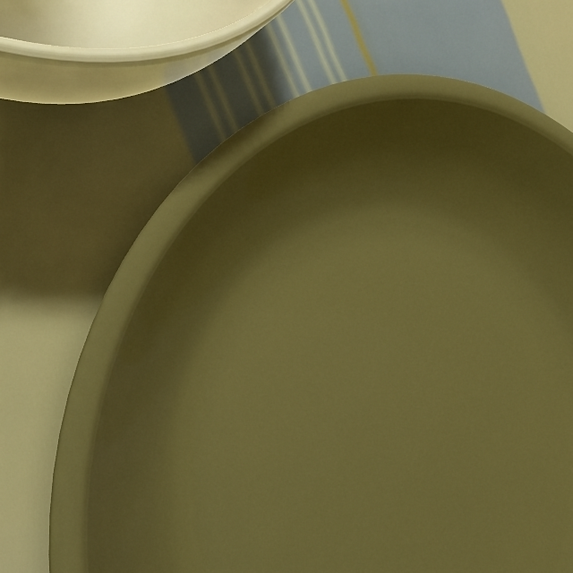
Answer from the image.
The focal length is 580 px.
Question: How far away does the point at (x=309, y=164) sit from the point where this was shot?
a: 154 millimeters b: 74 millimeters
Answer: a

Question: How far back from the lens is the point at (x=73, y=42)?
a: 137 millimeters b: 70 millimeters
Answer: a

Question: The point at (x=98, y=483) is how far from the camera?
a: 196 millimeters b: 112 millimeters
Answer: b

